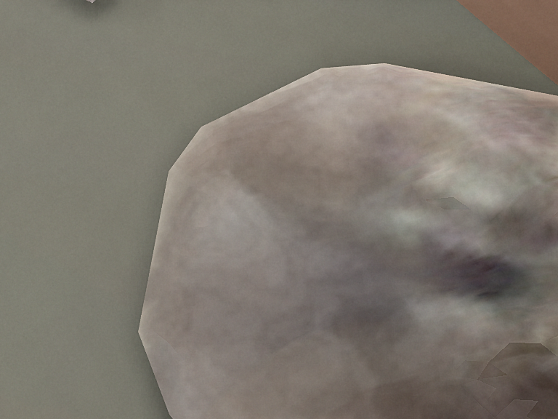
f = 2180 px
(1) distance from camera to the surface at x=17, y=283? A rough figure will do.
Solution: roughly 0.50 metres
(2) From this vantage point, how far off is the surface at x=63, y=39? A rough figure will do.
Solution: roughly 0.57 metres
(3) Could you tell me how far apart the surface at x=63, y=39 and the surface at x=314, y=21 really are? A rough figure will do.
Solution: roughly 0.07 metres
